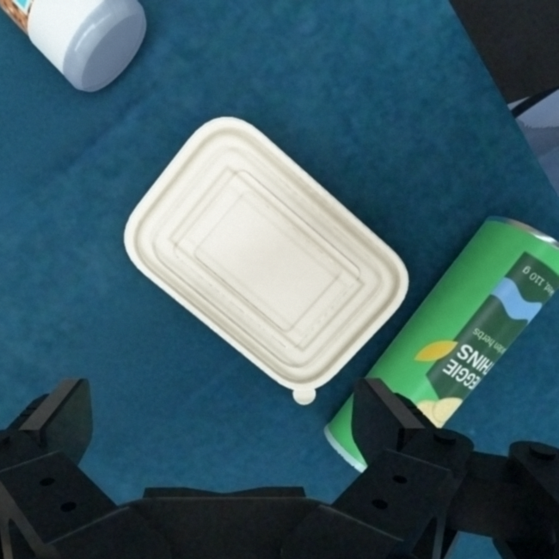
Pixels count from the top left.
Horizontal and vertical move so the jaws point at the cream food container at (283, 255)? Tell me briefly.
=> Roughly 44 mm right and 28 mm up.
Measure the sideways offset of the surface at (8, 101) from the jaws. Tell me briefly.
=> Just about 155 mm left.
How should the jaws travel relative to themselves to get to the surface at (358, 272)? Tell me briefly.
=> The fingertips need to go 97 mm right, 16 mm up and 178 mm forward.
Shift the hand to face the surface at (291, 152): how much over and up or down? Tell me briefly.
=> You'd go 53 mm right and 100 mm up.
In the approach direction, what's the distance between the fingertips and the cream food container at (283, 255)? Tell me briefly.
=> 181 mm more.
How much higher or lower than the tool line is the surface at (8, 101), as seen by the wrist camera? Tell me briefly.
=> Approximately 135 mm up.
